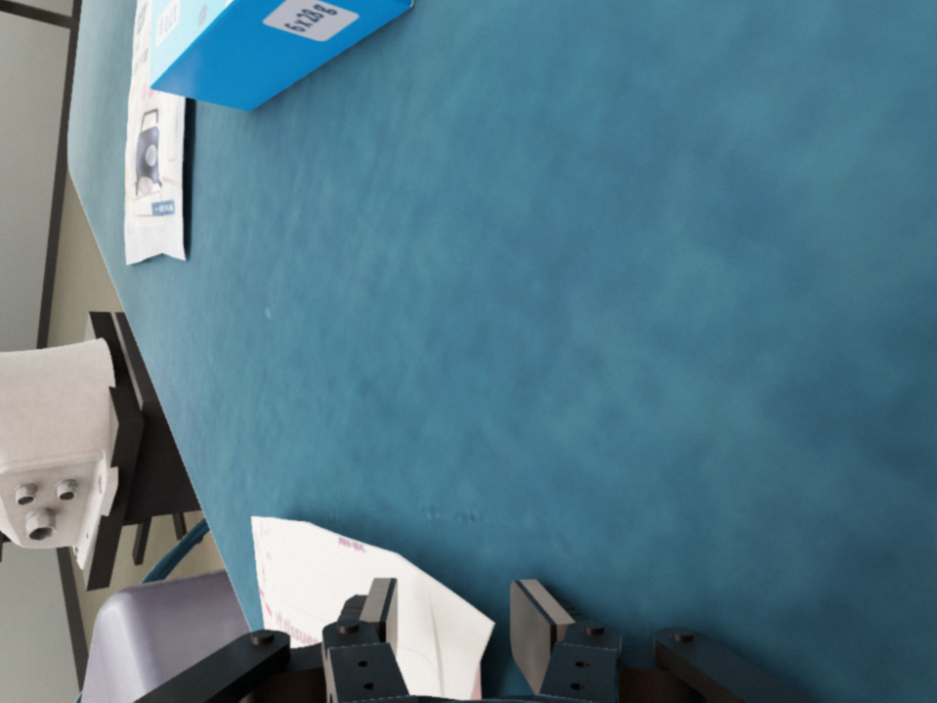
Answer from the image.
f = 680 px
For the fingers to point straight at the spot at pixel 222,355, how much horizontal and vertical travel is needed?

13.6 cm to the left, then 7.7 cm up

How far apart sideways are the gripper tips and the spot at pixel 249,487, and in what direction?

10.9 cm to the left

How far are the tips of the gripper jaws from the spot at pixel 454,234?

roughly 12.2 cm

In the approach direction, what's the distance between the fingertips and the spot at pixel 249,487?

roughly 18.1 cm

Would a 27 cm advance of the TCP along its approach vector fall short of the spot at pixel 222,355?

nope

